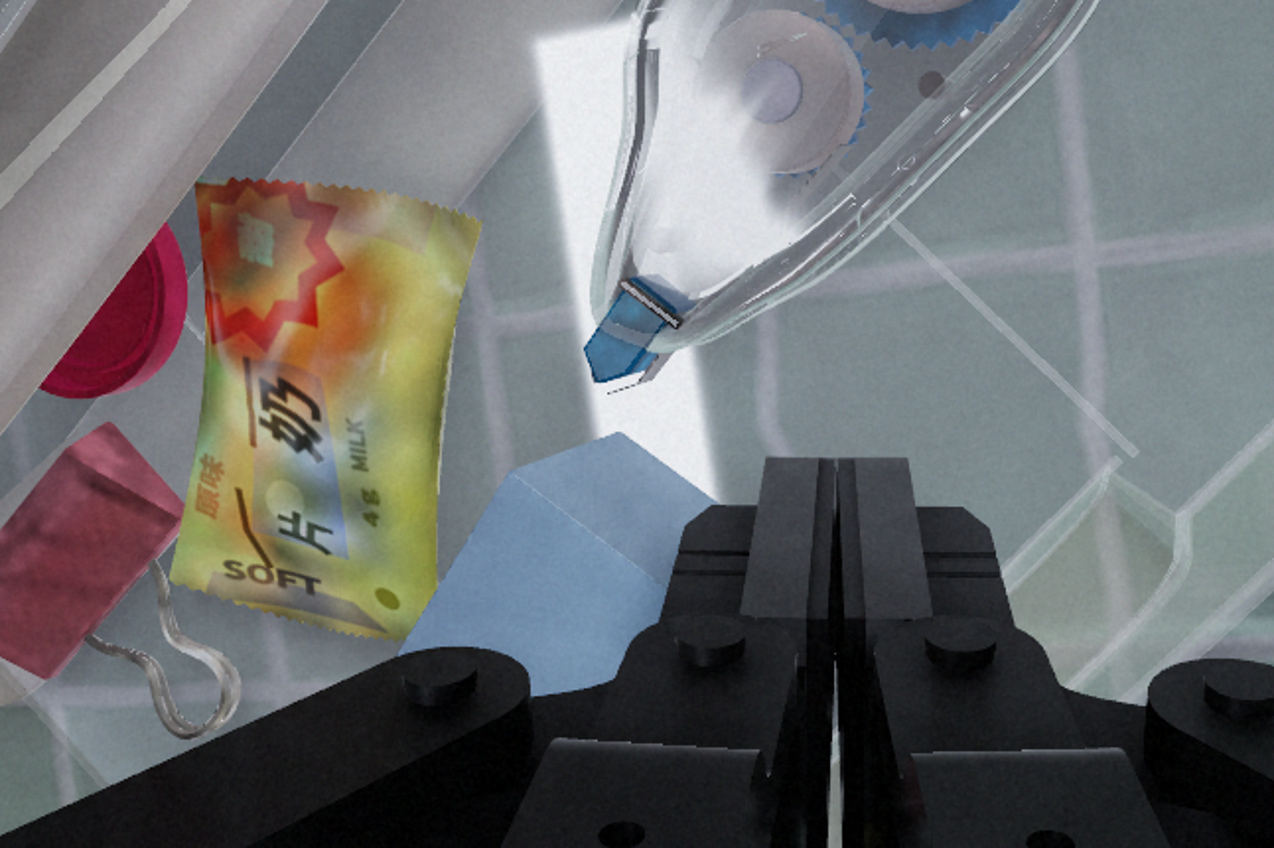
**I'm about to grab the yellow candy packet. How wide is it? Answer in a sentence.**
I'd say 32 millimetres.

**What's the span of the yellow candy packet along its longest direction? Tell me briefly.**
Maybe 58 millimetres.

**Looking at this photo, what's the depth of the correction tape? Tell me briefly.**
182 millimetres from the camera.

